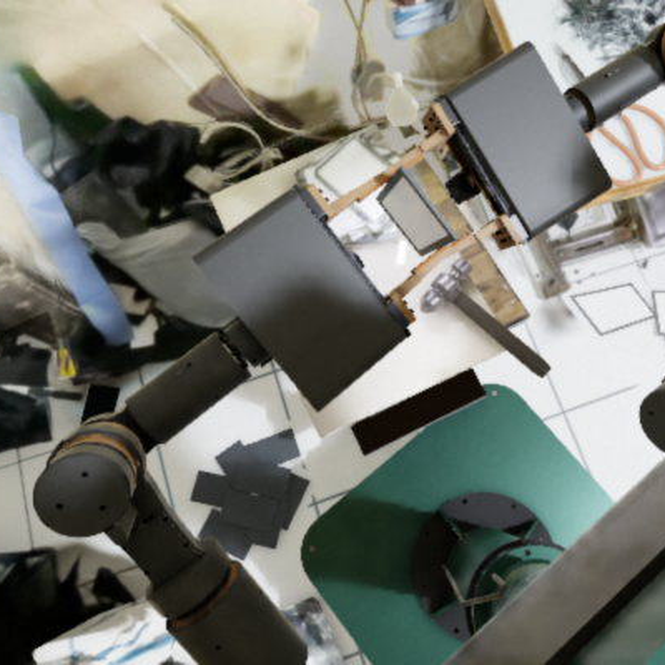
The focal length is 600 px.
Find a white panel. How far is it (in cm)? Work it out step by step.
Location: (604, 303)
Edge pixels: (606, 287), (620, 328)
Size in pixels = √((620 - 606)² + (328 - 287)²) = 43 px
Physical size ≈ 10.3 cm
Depth = focal length · physical size / size in pixels = 600 · 10.3 / 43 = 143.7 cm
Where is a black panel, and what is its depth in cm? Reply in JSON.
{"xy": [206, 487], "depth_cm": 132.2}
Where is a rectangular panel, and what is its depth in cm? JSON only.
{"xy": [433, 236], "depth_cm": 48.4}
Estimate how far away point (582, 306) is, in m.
1.426
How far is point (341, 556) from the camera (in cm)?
105.9
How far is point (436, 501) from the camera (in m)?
1.082
